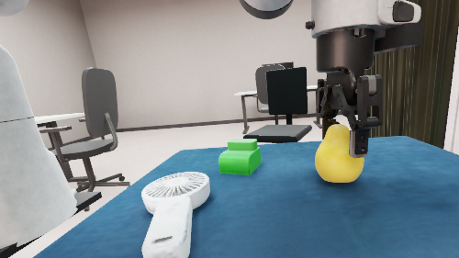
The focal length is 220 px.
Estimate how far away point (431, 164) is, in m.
0.382
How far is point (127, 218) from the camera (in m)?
0.300
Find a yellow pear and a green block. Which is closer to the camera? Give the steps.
Yellow pear: pixel (332, 160), depth ~ 31.9 cm
Green block: pixel (236, 162), depth ~ 41.0 cm
Comparison: 31.9 < 41.0
Closer: yellow pear
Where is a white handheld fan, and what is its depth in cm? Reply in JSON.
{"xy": [170, 203], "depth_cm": 27.6}
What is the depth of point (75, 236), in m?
0.272
